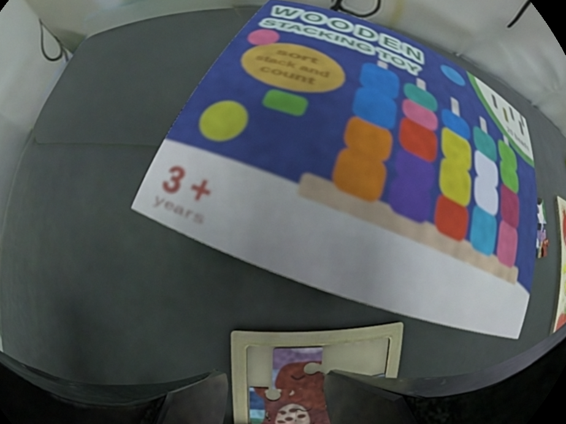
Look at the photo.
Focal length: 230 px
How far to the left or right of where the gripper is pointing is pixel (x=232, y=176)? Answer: 0.016 meters left
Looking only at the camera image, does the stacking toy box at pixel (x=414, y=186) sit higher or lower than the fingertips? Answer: Higher
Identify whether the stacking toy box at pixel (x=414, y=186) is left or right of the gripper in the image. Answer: Right
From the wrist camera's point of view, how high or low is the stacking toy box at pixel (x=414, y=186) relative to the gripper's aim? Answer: 0.071 meters up
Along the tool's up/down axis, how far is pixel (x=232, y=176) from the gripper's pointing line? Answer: 0.074 meters up
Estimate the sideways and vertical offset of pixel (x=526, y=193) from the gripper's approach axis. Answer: 0.161 meters right, then 0.073 meters up
